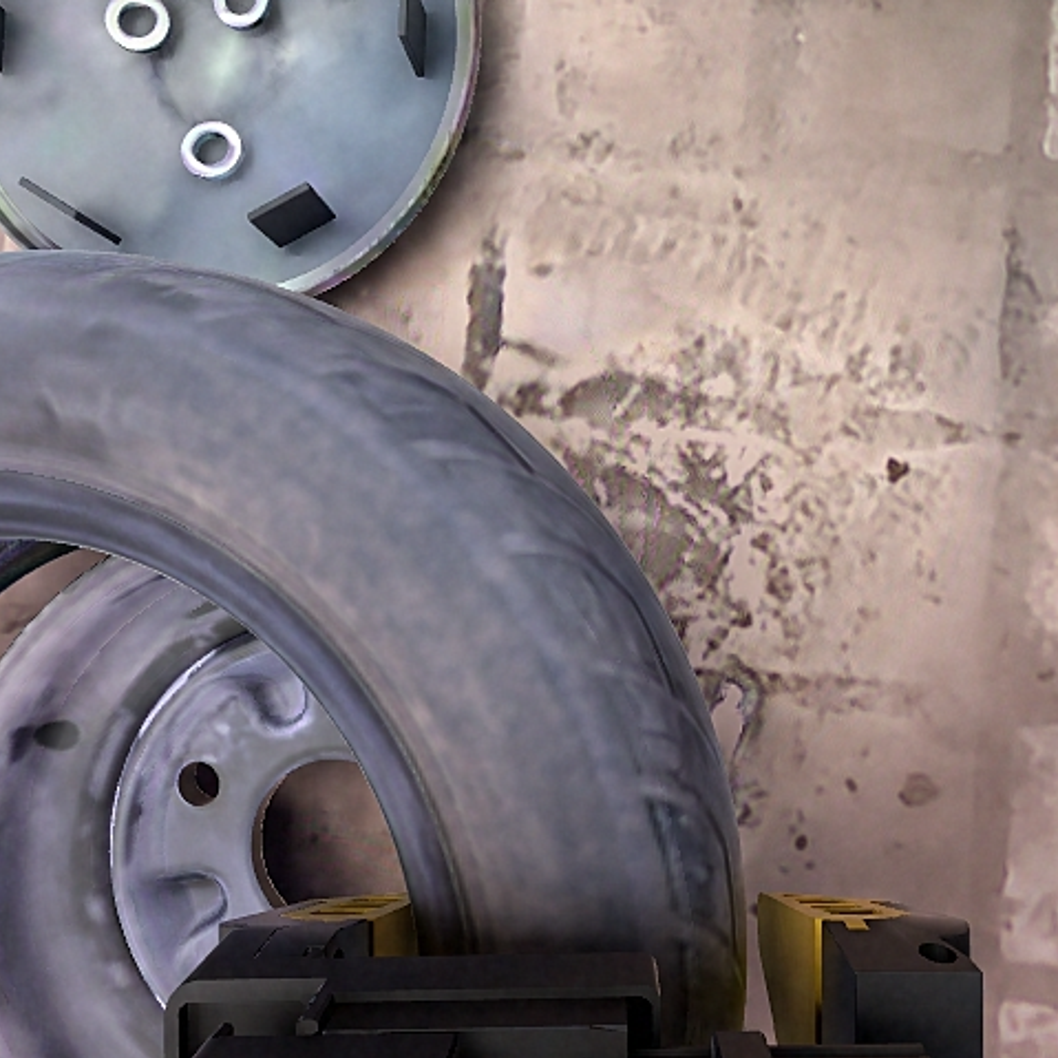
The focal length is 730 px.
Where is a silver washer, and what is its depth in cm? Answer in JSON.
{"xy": [160, 9], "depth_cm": 27.9}
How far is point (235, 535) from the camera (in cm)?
15.1
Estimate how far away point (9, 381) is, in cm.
15.0
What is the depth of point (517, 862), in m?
0.14
